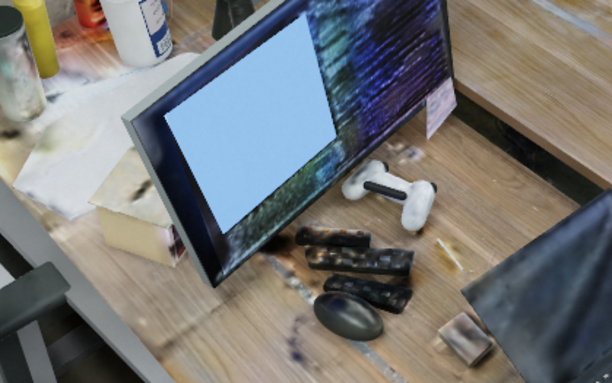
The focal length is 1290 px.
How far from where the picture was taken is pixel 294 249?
83.48 inches

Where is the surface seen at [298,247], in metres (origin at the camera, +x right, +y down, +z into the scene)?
(-0.012, 0.093, 2.122)

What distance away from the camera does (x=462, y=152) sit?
2255 millimetres

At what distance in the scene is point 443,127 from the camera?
229.9 cm

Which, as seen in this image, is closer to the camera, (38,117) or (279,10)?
(279,10)

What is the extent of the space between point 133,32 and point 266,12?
0.612 metres

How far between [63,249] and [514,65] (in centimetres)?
85.4

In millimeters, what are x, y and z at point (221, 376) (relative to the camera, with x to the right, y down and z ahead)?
(-129, 281, 1952)

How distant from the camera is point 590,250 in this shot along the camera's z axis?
6.420 feet

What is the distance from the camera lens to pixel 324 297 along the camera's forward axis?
2007 millimetres

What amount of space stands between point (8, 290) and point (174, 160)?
0.480 meters

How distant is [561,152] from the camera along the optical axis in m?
2.154

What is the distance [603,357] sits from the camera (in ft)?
6.316

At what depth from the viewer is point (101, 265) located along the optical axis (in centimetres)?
211.4

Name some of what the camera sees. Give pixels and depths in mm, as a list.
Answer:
- black computer mouse (362, 315): 1975 mm
- cream box (159, 246): 2080 mm
- remote control (320, 237): 2113 mm
- black laptop (583, 307): 1934 mm
- white game controller (396, 192): 2135 mm
- thermos (27, 97): 2319 mm

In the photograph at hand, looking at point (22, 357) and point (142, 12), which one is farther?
point (142, 12)

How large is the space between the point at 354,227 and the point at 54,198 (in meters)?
0.522

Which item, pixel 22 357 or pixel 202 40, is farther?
pixel 202 40
